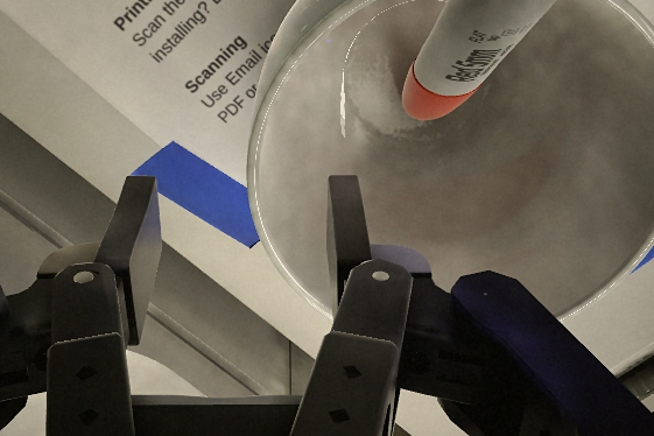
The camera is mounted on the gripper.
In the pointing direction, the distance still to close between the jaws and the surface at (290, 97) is 3 inches.
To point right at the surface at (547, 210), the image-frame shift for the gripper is down.
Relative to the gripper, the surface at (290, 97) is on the right.
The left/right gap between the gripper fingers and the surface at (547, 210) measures 4 inches to the right.
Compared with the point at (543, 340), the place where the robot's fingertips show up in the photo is higher.
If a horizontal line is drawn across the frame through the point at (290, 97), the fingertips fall below it.
